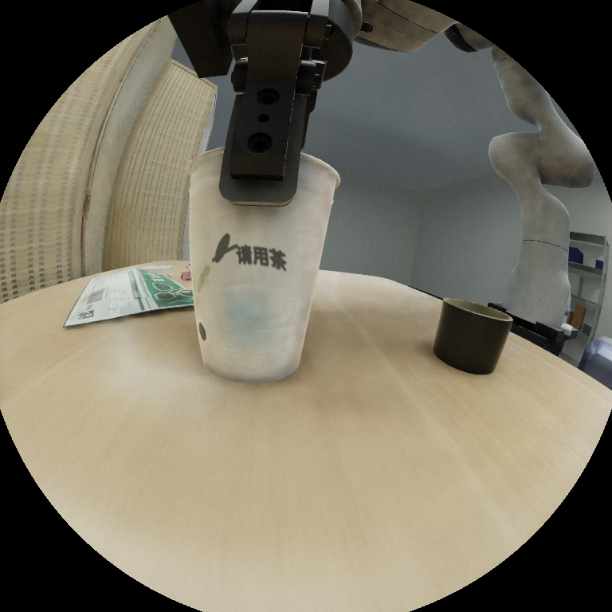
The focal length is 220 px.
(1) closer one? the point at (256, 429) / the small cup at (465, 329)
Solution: point at (256, 429)
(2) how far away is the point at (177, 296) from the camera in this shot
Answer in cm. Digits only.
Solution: 20.1
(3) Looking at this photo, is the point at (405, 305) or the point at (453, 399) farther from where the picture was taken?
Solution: point at (405, 305)
